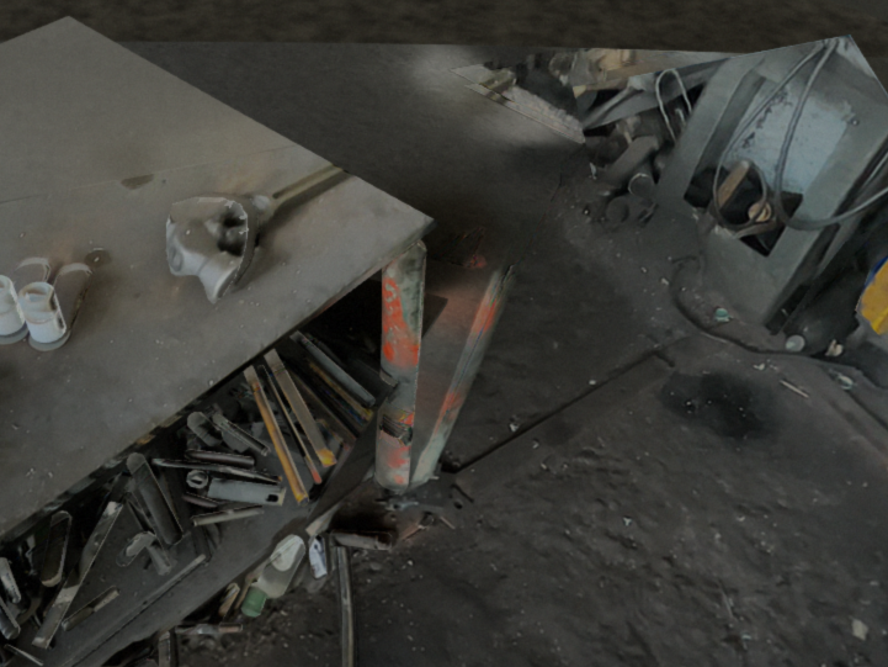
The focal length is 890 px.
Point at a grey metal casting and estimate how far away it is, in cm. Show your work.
Pixel: (190, 226)
Edges: (166, 250), (244, 250)
Size in the image = 244 - 166 = 78 px
Physical size ≈ 8.1 cm
Depth = focal length * physical size / size in the image = 890 * 8.1 / 78 = 92.4 cm
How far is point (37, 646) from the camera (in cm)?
92.6
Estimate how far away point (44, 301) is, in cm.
83.7
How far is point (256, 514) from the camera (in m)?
1.048
